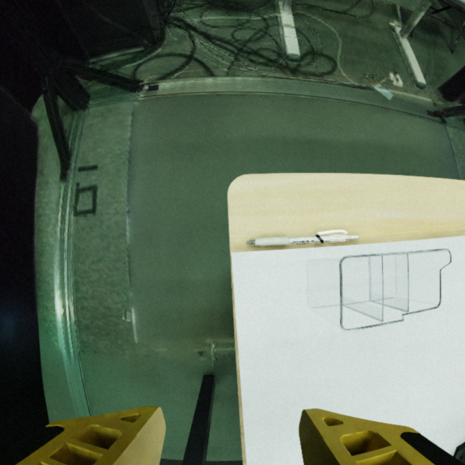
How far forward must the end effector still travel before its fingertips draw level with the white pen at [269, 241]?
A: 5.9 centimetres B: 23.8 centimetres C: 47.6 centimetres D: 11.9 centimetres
B
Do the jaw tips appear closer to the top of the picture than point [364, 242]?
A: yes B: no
B
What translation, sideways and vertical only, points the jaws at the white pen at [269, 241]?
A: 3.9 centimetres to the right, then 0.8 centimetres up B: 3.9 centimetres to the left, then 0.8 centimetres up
A
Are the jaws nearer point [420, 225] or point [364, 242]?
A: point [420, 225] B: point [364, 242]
B
